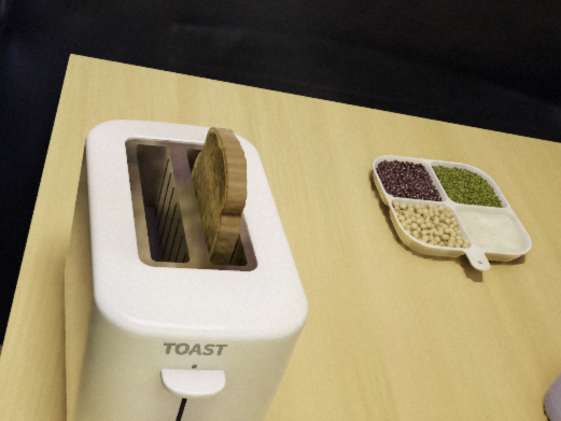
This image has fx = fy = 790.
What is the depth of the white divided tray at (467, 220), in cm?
87.4
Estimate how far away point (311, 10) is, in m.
1.202
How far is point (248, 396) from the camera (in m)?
0.517
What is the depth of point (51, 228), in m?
0.752
